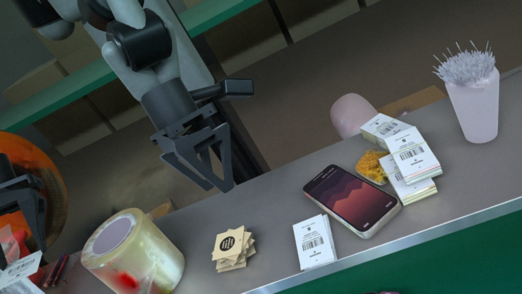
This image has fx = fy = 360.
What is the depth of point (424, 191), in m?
0.471
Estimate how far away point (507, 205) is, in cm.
42.4
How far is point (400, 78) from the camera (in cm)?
207.5
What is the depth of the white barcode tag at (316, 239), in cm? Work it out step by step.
Physical size: about 4.6 cm
Opposite edges: (296, 246), (328, 236)
Apparent size = sqrt((328 - 296)^2 + (246 - 236)^2) = 34 px
Depth = focal length * physical size / apparent size = 360 * 4.6 / 34 = 48.7 cm
